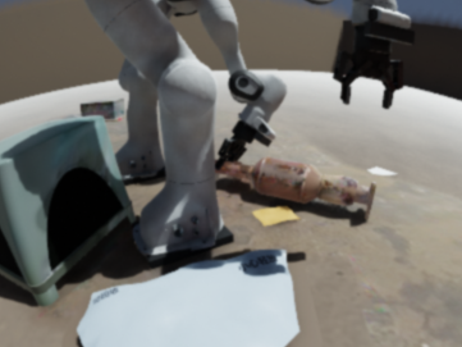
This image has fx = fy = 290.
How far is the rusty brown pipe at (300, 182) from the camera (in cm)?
86.8
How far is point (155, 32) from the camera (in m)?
0.438
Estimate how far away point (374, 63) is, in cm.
48.0
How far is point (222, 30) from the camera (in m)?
0.789
